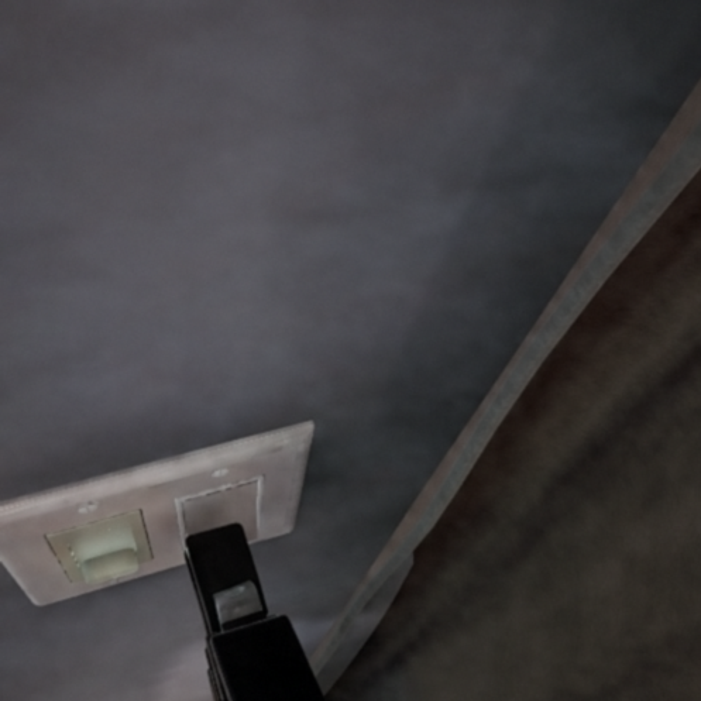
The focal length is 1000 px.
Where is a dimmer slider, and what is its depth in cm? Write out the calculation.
Location: (109, 570)
Opposite edges: (83, 573), (136, 558)
Span in the image = sqrt((136 - 83)^2 + (573 - 558)^2) = 55 px
Real span: about 2.1 cm
Depth = focal length * real span / span in the image = 1000 * 2.1 / 55 = 38.2 cm
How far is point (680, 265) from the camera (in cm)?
32.0
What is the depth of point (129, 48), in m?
0.170
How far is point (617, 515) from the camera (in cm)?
44.3
